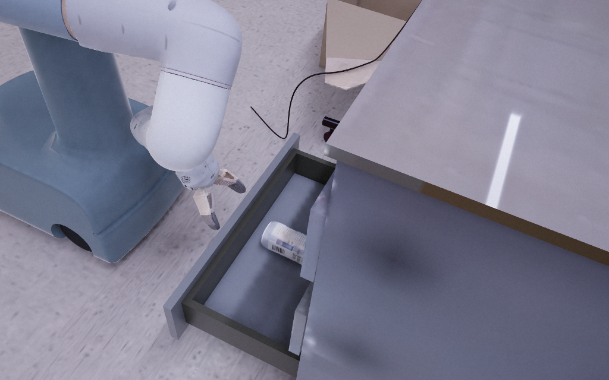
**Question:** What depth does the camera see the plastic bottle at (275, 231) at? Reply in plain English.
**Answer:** The camera is 1114 millimeters from the plastic bottle at (275, 231).

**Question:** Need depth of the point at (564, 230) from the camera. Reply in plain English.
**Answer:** It's roughly 380 millimeters from the lens.

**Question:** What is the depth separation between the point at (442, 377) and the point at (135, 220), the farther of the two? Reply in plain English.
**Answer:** Close to 608 millimeters.

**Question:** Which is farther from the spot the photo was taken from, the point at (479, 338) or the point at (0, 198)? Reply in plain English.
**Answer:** That's the point at (0, 198).

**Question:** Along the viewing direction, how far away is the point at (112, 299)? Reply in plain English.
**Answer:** About 1225 millimeters from the camera.

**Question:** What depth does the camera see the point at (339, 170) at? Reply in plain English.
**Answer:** Close to 444 millimeters.

